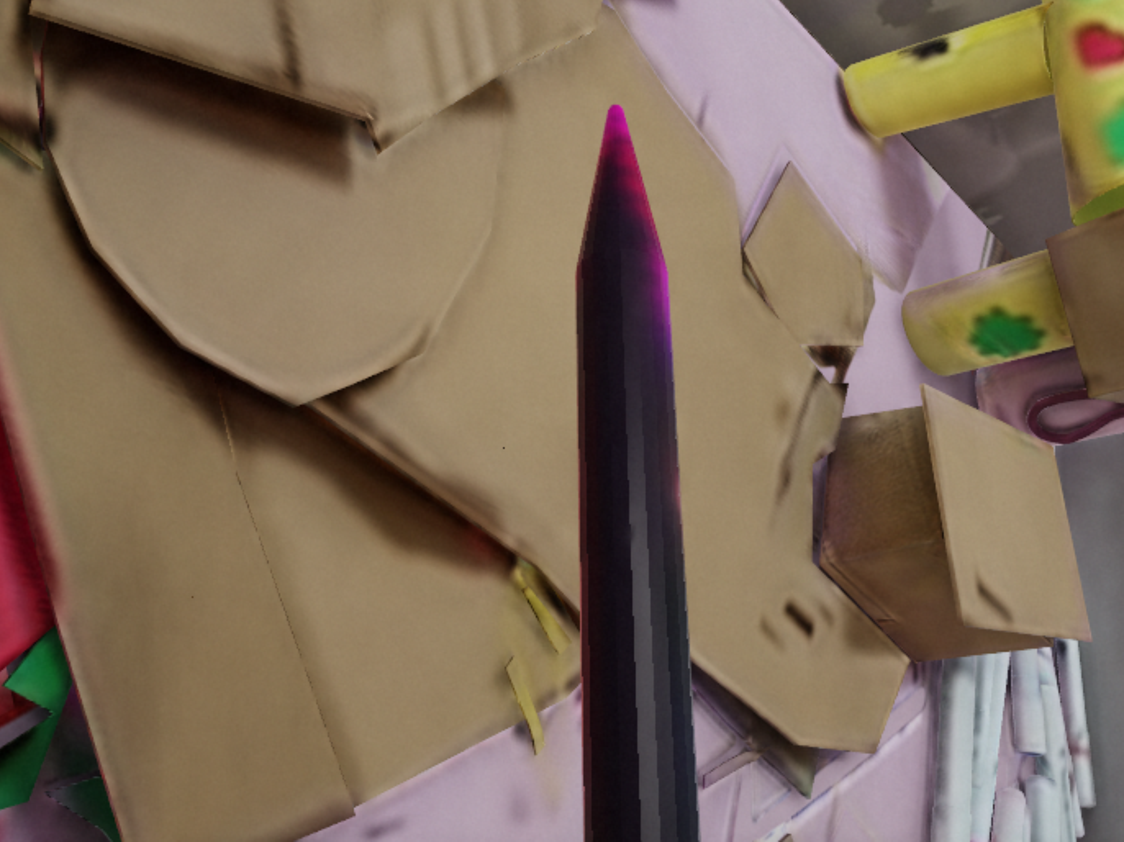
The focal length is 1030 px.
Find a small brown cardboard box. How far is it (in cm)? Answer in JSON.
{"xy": [990, 510], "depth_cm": 43.4}
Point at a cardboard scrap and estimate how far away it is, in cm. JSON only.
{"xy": [798, 267], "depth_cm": 51.7}
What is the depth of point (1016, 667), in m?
0.555
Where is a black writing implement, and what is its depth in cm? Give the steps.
Position in the image: (616, 534)
Edge pixels: (578, 475), (679, 472)
Size in pixels = sqrt((679 - 578)**2 + (475 - 472)**2) = 101 px
Actual size ~ 1.1 cm
Depth = focal length * actual size / size in pixels = 1030 * 1.1 / 101 = 11.2 cm
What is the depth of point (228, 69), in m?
0.285
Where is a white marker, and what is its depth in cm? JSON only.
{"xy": [978, 813], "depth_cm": 47.6}
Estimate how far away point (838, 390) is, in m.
0.501
